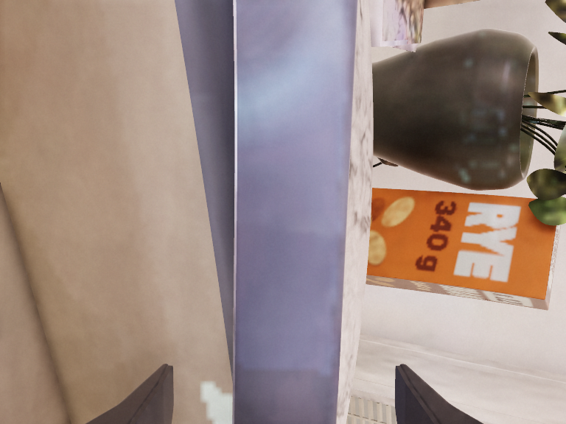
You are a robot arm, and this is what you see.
### farther from camera: the point at (x=112, y=237) or the potted plant at (x=472, y=110)?
The potted plant at (x=472, y=110).

### farther from camera: the point at (x=514, y=277) or the point at (x=98, y=263)?
The point at (x=514, y=277).

### farther from camera: the point at (x=349, y=263) or the point at (x=332, y=360)?
The point at (x=349, y=263).

### Depth to the point at (x=469, y=160), please.
65 centimetres.

### i need the depth for the point at (x=502, y=227)
66 centimetres.

### Could you tell me how far apart the point at (x=332, y=360) and the potted plant at (x=472, y=110) really are?
53 centimetres.

